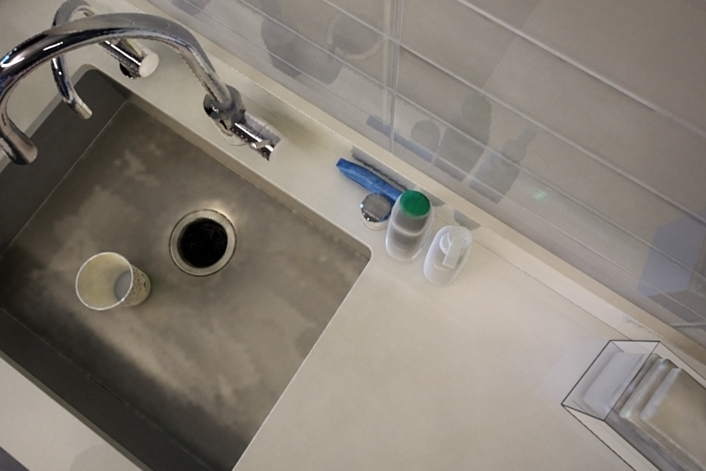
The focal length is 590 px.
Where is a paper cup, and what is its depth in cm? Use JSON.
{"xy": [97, 285], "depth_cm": 95.5}
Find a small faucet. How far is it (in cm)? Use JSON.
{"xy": [124, 51], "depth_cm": 84.9}
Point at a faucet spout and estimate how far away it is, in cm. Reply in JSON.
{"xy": [84, 113], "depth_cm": 75.3}
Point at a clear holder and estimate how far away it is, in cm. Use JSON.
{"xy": [656, 416], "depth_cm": 61.8}
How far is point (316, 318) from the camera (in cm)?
98.6
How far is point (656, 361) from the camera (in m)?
0.674
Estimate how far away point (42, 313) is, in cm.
99.9
